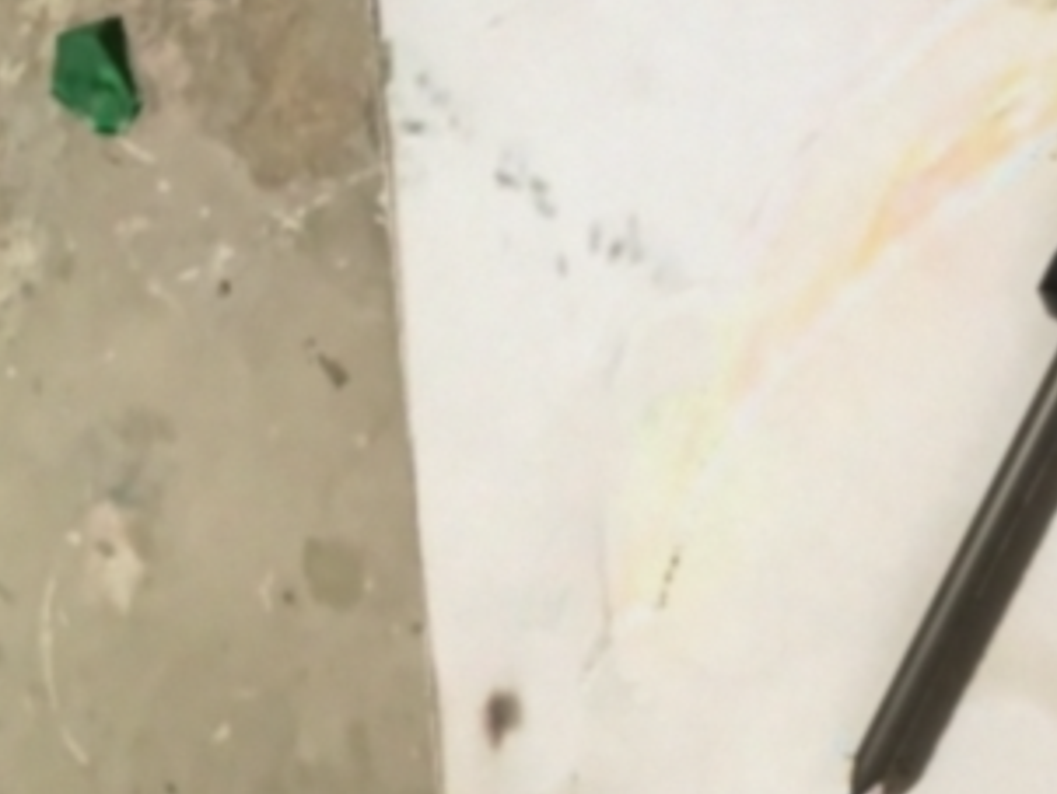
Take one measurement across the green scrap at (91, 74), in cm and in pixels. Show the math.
Real size: about 5.2 cm
Opposite edges: (78, 28), (109, 135)
Size in pixels = sqrt((109 - 78)^2 + (135 - 28)^2) = 111 px
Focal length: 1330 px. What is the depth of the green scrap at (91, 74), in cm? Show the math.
Distance = focal length * real size / size in pixels = 1330 * 5.2 / 111 = 62.3 cm
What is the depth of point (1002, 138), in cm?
22.6
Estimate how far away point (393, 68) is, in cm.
26.3
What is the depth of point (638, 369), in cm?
24.8
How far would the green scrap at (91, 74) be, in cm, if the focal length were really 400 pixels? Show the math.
Distance = focal length * real size / size in pixels = 400 * 5.2 / 111 = 18.7 cm
